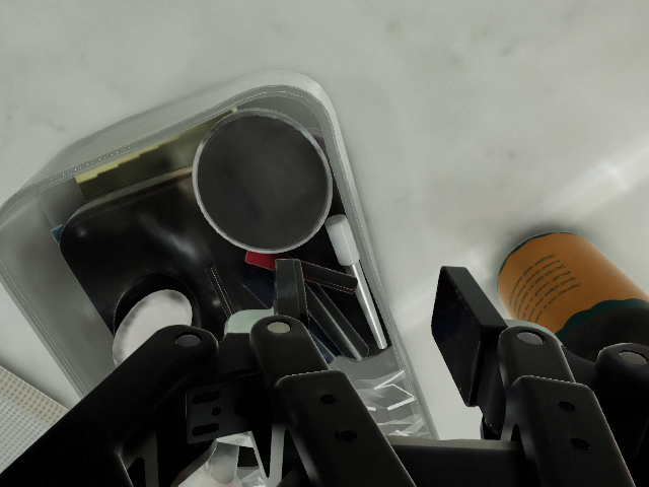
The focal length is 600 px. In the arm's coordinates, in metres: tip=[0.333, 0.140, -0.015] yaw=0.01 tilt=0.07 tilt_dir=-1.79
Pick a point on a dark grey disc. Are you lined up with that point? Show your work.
Dark grey disc: pixel (276, 174)
Where the gripper would land: (347, 214)
Error right in the image ~ -0.027 m
Error up in the image ~ 0.008 m
Image right, in the arm's axes = (cos(yaw), sin(yaw)) = (cos(0.01), sin(0.01)) = (1.000, 0.010)
Image up, in the arm's axes = (-sin(yaw), cos(yaw)) = (-0.010, 1.000)
Move = error right * image right + error up * image up = -0.027 * (1.000, 0.010) + 0.008 * (-0.010, 1.000) = (-0.027, 0.008) m
New position = tip + move = (0.333, 0.140) + (-0.027, 0.008) = (0.306, 0.148) m
Distance to move = sqrt((-0.027)**2 + 0.008**2) = 0.028 m
Lined up (within 0.02 m)? 0.028 >= 0.02, so no
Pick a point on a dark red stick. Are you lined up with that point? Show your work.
Dark red stick: pixel (322, 277)
Where the gripper would land: (347, 214)
Error right in the image ~ -0.004 m
Error up in the image ~ -0.036 m
Image right, in the arm's axes = (cos(yaw), sin(yaw)) = (cos(0.01), sin(0.01)) = (1.000, 0.010)
Image up, in the arm's axes = (-sin(yaw), cos(yaw)) = (-0.010, 1.000)
Move = error right * image right + error up * image up = -0.004 * (1.000, 0.010) + (-0.036) * (-0.010, 1.000) = (-0.004, -0.036) m
New position = tip + move = (0.333, 0.140) + (-0.004, -0.036) = (0.329, 0.104) m
Distance to move = sqrt((-0.004)**2 + (-0.036)**2) = 0.036 m
Lined up (within 0.02 m)? 0.036 >= 0.02, so no
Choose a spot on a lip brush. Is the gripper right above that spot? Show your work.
Lip brush: pixel (339, 225)
Where the gripper would land: (347, 214)
Error right in the image ~ 0.001 m
Error up in the image ~ -0.015 m
Image right, in the arm's axes = (cos(yaw), sin(yaw)) = (cos(0.01), sin(0.01)) = (1.000, 0.010)
Image up, in the arm's axes = (-sin(yaw), cos(yaw)) = (-0.010, 1.000)
Move = error right * image right + error up * image up = 0.001 * (1.000, 0.010) + (-0.015) * (-0.010, 1.000) = (0.001, -0.015) m
New position = tip + move = (0.333, 0.140) + (0.001, -0.015) = (0.334, 0.125) m
Distance to move = sqrt(0.001**2 + (-0.015)**2) = 0.015 m
Lined up (within 0.02 m)? 0.015 < 0.02, so yes
